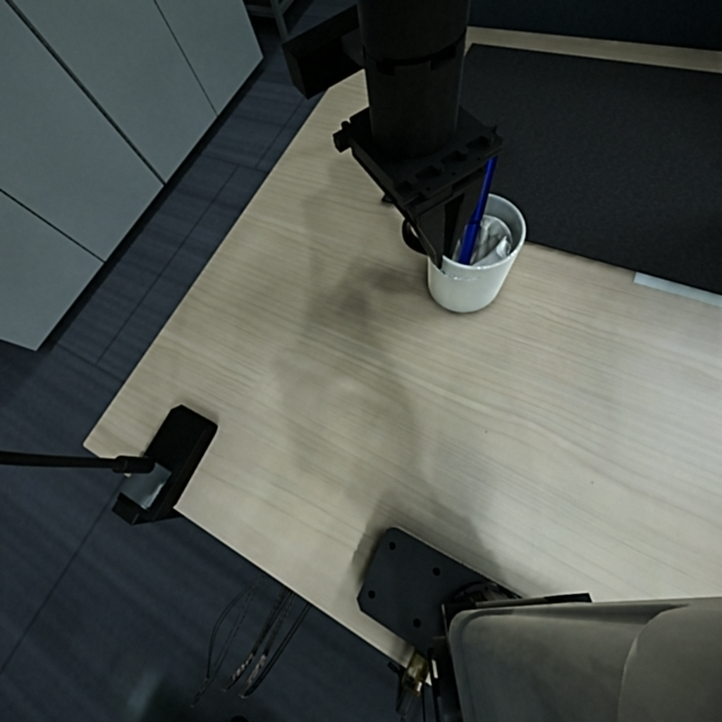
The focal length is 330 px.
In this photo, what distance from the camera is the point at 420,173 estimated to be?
218 millimetres

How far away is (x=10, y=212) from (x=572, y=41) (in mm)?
1620

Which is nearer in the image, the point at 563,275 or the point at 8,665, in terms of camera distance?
the point at 563,275

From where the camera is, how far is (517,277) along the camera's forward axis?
1.222ft

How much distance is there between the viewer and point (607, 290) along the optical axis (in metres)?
0.352

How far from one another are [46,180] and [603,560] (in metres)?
1.778

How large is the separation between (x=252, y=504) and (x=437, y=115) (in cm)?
35.6

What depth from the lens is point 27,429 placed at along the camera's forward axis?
4.190ft

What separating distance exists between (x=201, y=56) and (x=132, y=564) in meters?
2.042

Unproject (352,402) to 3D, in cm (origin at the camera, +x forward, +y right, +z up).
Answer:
(35.4, -0.9, -4.5)

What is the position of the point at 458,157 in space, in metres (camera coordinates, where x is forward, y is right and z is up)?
(0.221, 0.065, 0.135)

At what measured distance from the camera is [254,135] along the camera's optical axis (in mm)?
1635

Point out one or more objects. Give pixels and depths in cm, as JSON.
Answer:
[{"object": "blue pen", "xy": [465, 259], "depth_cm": 33.3}]

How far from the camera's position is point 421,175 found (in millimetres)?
220

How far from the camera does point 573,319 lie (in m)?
0.347

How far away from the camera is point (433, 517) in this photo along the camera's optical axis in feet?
1.005

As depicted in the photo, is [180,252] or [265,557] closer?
[265,557]
